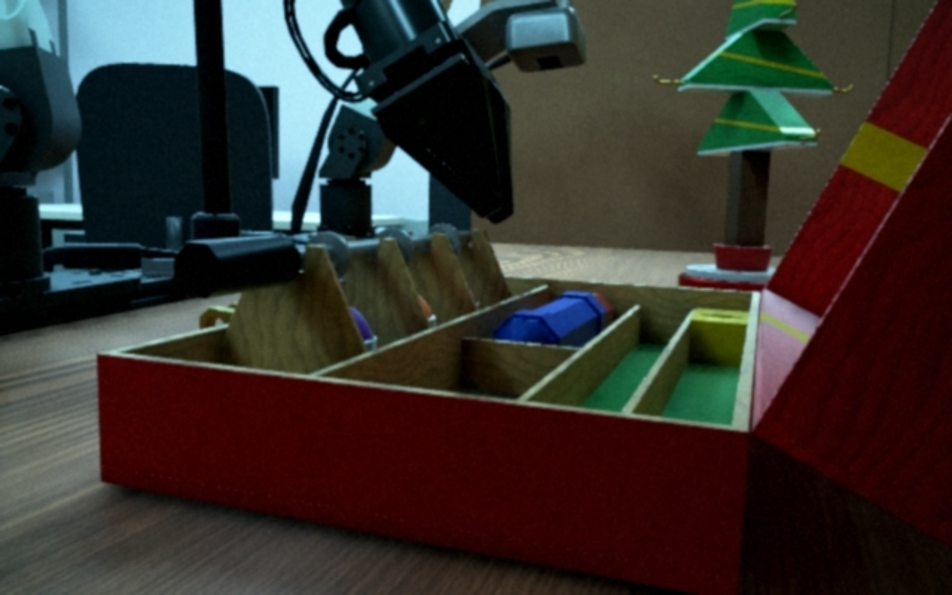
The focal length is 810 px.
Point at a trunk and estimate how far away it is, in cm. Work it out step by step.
Pixel: (753, 198)
Endpoints: (727, 197), (767, 199)
Size in the image = √((767 − 727)² + (199 − 197)²) = 40 px
Physical size ≈ 3.4 cm
Distance = focal length × physical size ÷ size in the image = 810 × 3.4 ÷ 40 = 68.8 cm
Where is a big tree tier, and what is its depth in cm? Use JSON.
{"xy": [751, 113], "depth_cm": 67.7}
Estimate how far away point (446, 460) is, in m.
0.203
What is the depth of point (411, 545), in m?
0.211
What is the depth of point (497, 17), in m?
0.472
